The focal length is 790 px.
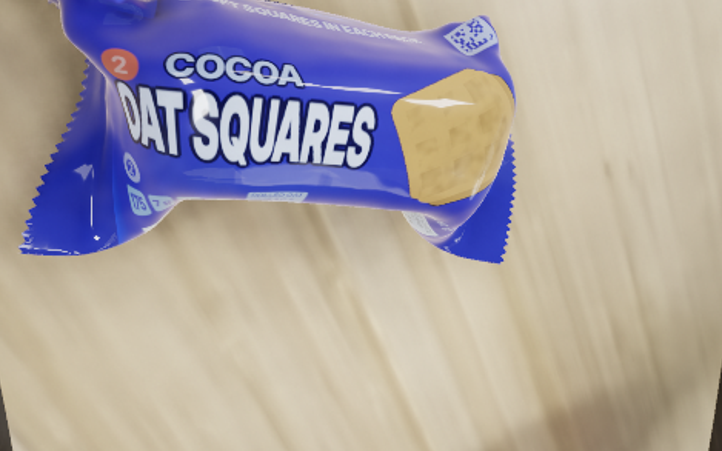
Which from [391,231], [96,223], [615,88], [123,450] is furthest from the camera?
[615,88]

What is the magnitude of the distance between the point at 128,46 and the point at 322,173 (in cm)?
4.8

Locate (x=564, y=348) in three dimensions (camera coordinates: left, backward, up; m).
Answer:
(-0.078, -0.303, -0.047)

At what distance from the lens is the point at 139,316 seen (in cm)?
21.7

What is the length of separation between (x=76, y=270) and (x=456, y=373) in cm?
13.8

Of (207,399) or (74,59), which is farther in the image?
(207,399)

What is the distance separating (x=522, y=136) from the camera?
264 millimetres

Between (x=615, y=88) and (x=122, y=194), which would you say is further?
(x=615, y=88)

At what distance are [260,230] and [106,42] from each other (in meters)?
0.084

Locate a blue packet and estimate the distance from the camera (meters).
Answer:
(170, 74), 0.152 meters

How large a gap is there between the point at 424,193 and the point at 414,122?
20mm

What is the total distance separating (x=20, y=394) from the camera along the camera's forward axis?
208 millimetres

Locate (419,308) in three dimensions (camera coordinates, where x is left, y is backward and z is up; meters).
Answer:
(-0.020, -0.264, -0.028)

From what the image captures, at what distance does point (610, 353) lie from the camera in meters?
0.317

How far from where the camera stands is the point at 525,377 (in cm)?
29.8

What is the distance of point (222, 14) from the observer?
16.4cm

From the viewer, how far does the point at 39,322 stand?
20.5 centimetres

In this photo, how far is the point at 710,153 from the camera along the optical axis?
311mm
